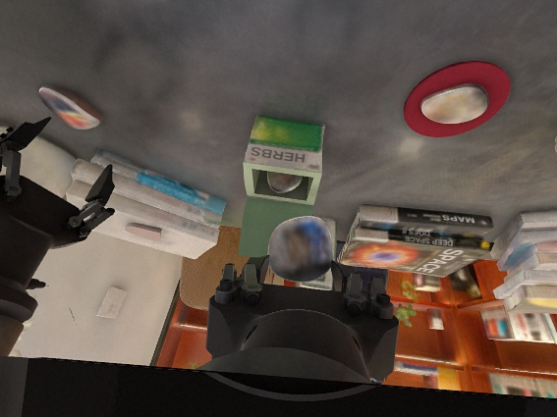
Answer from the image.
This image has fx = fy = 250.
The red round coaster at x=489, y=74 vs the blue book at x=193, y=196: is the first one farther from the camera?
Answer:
nope
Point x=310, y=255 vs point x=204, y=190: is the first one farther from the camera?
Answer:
nope
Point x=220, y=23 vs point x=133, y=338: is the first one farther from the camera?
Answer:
nope
